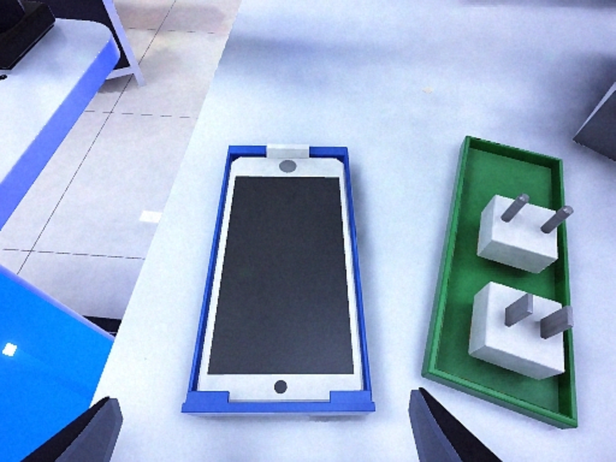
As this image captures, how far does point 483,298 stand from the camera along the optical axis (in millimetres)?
131

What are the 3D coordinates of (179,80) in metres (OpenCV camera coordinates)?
(-0.532, -0.627, 1.428)

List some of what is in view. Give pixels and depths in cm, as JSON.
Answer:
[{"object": "blue case", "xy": [208, 404], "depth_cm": 11.4}, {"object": "flat plug", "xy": [534, 348], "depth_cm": 11.6}, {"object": "phone", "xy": [303, 242], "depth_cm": 15.2}, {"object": "round-pin plug", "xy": [507, 231], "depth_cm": 14.2}]

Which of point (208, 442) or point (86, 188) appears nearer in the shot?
point (208, 442)

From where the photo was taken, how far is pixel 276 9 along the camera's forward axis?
0.29 meters

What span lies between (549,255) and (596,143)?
112 mm

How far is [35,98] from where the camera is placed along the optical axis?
222 millimetres

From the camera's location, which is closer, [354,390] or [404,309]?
[354,390]

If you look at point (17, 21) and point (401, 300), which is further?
point (17, 21)

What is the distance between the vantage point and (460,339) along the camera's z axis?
138 millimetres

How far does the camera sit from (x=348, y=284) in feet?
0.46

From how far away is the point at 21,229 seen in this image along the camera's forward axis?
3.333 ft

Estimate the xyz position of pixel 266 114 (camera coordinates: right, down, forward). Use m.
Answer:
(-0.026, -0.072, 0.215)

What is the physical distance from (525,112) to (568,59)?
83 mm

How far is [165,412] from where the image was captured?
125 millimetres

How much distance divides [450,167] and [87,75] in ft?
0.82

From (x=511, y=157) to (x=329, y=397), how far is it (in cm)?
16.5

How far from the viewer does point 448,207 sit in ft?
0.59
